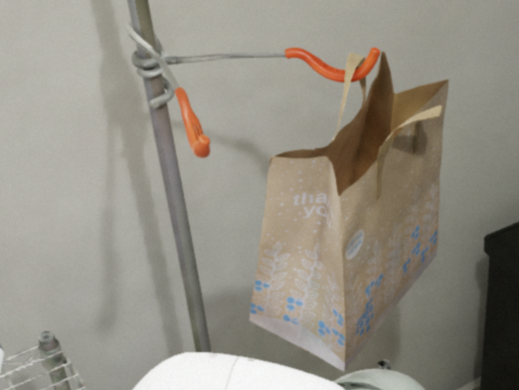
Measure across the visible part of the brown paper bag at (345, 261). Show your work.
Physical size ≈ 40.6 cm
Opposite edges: (332, 365), (367, 96)
Size in pixels = sqrt((367 - 332)^2 + (365 - 96)^2) = 271 px
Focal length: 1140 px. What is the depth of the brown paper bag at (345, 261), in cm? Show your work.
Distance = focal length * physical size / size in pixels = 1140 * 40.6 / 271 = 170.8 cm
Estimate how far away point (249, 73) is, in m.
1.907
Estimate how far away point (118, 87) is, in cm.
177.4
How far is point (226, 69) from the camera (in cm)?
187.4
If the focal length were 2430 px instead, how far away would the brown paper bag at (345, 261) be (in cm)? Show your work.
Distance = focal length * physical size / size in pixels = 2430 * 40.6 / 271 = 364.1 cm
